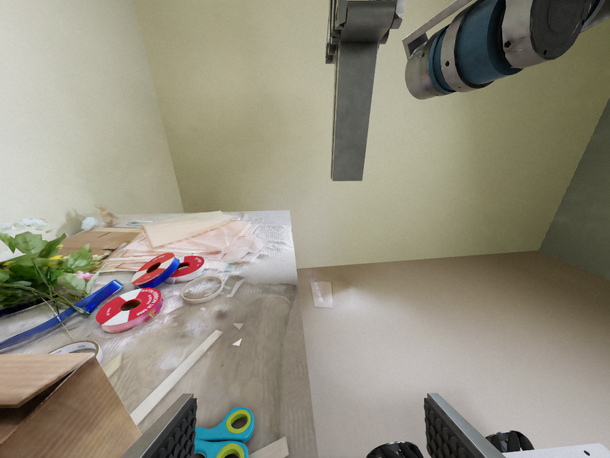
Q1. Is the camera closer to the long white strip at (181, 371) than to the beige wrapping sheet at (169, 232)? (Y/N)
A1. Y

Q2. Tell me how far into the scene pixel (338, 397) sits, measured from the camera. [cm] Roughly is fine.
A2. about 92 centimetres

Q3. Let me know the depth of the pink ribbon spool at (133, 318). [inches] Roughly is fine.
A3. about 14 inches

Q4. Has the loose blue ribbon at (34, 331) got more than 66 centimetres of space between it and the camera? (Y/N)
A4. N

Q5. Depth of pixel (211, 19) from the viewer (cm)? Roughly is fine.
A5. about 117 centimetres

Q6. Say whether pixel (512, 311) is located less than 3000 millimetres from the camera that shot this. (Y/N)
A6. Y

